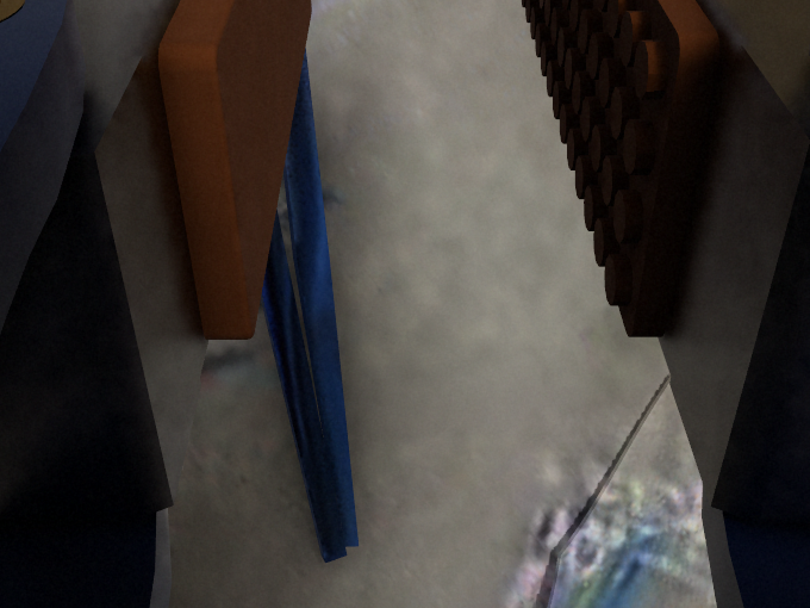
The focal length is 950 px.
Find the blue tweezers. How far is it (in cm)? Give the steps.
Location: (336, 496)
Endpoints: (263, 310), (334, 303)
Span in pixels = √((334 − 263)² + (310 − 303)²) = 71 px
Physical span ≈ 1.3 cm
Depth = focal length × physical span ÷ span in pixels = 950 × 1.3 ÷ 71 = 17.4 cm
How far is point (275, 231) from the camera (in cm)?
16.6
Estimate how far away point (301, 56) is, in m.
0.091
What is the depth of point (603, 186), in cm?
6.1
